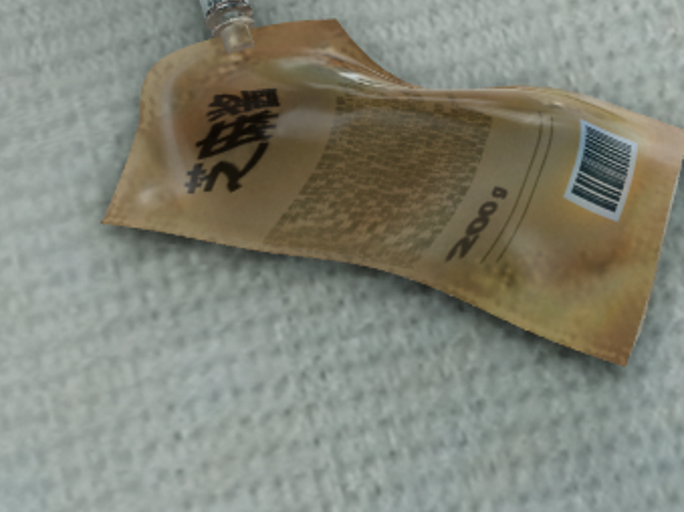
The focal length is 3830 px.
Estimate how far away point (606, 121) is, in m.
1.30
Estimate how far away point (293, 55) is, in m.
1.32
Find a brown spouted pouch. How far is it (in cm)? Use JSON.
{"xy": [251, 154], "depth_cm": 129.5}
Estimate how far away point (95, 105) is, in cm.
132.9
